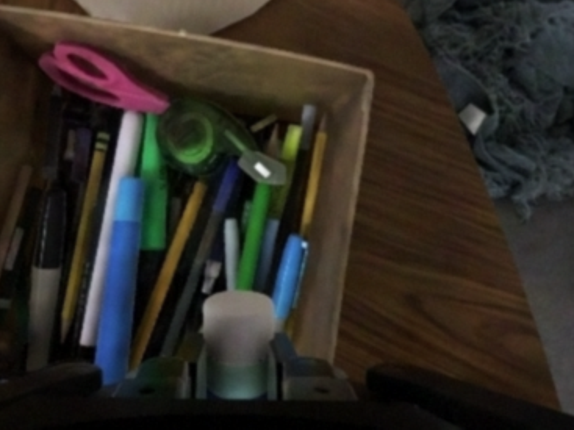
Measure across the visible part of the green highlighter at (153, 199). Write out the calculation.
Actual size ≈ 8.7 cm
Opposite edges: (152, 250), (155, 114)
Size in the image = √((155 - 152)² + (250 - 114)²) = 136 px
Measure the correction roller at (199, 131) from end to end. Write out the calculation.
Actual size ≈ 4.8 cm
Opposite edges: (183, 98), (218, 169)
Size in the image = √((218 - 183)² + (169 - 98)²) = 79 px
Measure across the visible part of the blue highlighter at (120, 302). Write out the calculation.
Actual size ≈ 1.7 cm
Opposite edges: (103, 301), (134, 304)
Size in the image = √((134 - 103)² + (304 - 301)²) = 31 px
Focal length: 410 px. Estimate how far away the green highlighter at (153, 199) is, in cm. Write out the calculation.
Depth = focal length · actual size / size in the image = 410 · 8.7 / 136 = 26.2 cm
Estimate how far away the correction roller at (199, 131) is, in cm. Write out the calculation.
Depth = focal length · actual size / size in the image = 410 · 4.8 / 79 = 24.9 cm
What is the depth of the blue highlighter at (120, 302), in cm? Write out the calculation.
Depth = focal length · actual size / size in the image = 410 · 1.7 / 31 = 22.5 cm
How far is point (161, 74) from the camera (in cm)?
25.0
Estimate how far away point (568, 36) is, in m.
0.694
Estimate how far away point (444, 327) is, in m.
0.305
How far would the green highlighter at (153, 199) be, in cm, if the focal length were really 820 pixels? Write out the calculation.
Depth = focal length · actual size / size in the image = 820 · 8.7 / 136 = 52.5 cm
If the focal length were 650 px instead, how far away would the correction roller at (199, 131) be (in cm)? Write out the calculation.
Depth = focal length · actual size / size in the image = 650 · 4.8 / 79 = 39.5 cm
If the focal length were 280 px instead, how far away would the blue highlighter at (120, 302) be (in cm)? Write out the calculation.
Depth = focal length · actual size / size in the image = 280 · 1.7 / 31 = 15.4 cm
